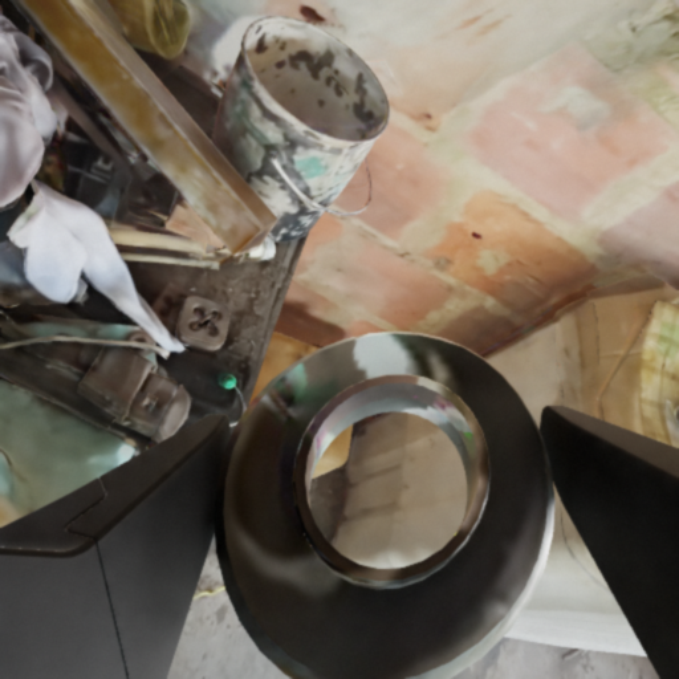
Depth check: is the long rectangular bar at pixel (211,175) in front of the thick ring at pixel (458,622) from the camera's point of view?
No
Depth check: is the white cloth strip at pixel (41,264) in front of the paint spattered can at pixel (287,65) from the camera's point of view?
Yes
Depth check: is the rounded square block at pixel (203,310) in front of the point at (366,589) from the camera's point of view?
No
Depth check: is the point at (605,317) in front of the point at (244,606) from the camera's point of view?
No
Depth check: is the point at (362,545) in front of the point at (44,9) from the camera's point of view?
No
